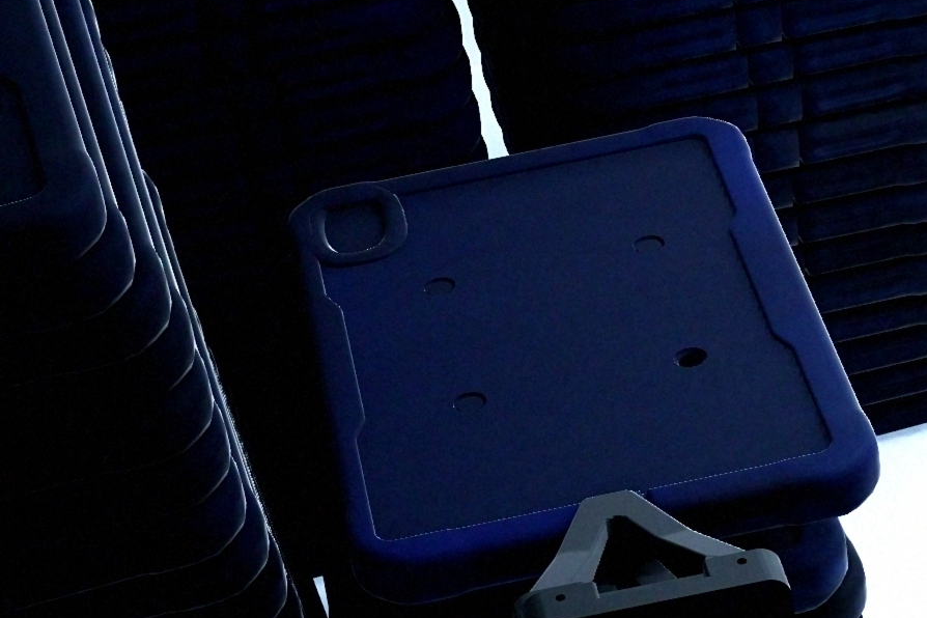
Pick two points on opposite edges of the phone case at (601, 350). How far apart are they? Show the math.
Physical span ≈ 14.6 cm
Edge pixels: (322, 406), (816, 307)
Apparent span = √((816 - 322)² + (406 - 307)²) = 504 px
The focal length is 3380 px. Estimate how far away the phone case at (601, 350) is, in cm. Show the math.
Distance from the camera = focal length × physical span / apparent span = 3380 × 14.6 / 504 = 97.9 cm
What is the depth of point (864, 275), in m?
1.173
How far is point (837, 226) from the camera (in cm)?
115.2
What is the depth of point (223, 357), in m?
1.147
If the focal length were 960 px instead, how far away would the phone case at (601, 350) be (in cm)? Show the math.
Distance from the camera = focal length × physical span / apparent span = 960 × 14.6 / 504 = 27.8 cm
